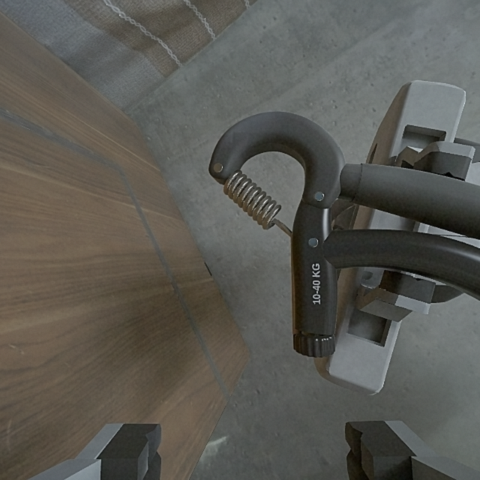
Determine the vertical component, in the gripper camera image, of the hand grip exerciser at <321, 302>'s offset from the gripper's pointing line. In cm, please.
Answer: Up: 3.6 centimeters
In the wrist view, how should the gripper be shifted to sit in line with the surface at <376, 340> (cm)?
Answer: Right: 8.0 centimeters, up: 0.7 centimeters
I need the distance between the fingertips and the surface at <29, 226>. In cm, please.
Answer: Approximately 31.2 centimeters
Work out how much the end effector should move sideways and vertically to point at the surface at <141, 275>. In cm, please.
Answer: Left: 16.4 centimeters, up: 4.2 centimeters
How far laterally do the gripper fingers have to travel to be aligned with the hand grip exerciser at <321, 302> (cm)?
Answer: Right: 3.2 centimeters
